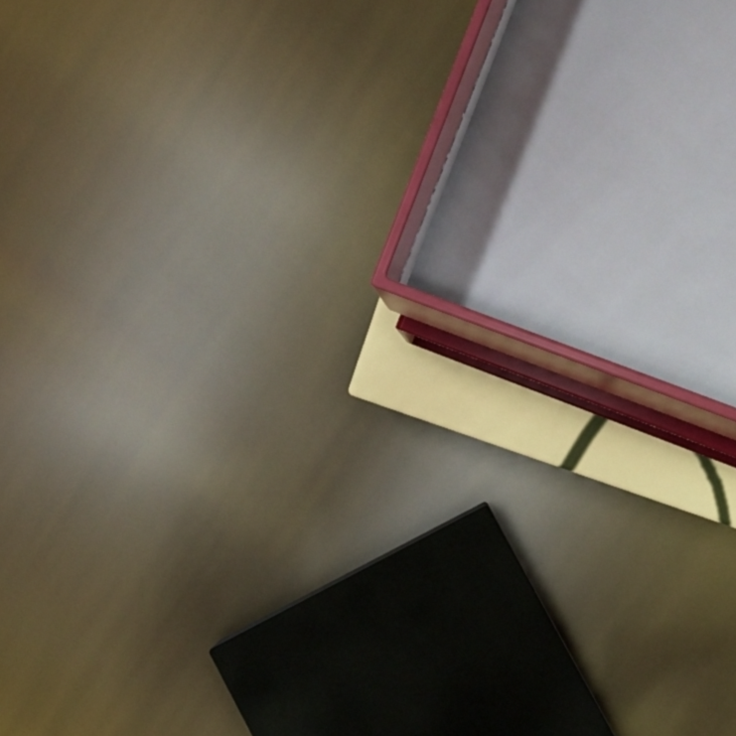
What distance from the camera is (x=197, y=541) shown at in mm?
166

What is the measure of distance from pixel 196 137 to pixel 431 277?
99mm

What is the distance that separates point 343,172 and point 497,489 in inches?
3.43

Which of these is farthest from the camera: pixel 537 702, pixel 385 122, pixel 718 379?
pixel 385 122

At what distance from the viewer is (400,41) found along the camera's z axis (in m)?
0.166

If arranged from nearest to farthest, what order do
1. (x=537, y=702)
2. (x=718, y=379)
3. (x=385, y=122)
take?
1. (x=718, y=379)
2. (x=537, y=702)
3. (x=385, y=122)

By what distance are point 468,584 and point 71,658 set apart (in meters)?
0.107

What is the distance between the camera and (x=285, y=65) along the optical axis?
0.170m

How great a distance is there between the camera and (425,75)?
0.540 feet

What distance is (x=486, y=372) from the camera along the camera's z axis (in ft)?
0.417

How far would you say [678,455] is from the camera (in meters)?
0.121

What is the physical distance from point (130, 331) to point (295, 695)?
10.0 centimetres

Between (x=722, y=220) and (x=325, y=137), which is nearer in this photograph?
(x=722, y=220)

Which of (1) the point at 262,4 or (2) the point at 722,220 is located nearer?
(2) the point at 722,220

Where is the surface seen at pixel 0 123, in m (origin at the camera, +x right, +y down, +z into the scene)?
(-0.097, -0.064, 0.180)

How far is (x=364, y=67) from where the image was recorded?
0.547 ft

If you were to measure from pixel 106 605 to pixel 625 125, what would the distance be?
0.528 feet

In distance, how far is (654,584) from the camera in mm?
150

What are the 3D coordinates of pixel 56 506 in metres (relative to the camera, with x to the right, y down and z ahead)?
(-0.082, 0.037, 0.172)

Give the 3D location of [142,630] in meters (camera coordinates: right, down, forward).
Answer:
(-0.059, 0.068, 0.166)

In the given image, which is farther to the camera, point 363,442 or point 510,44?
point 363,442

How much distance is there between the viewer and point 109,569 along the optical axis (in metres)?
0.169

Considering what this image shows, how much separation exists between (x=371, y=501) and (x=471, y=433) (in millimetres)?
43
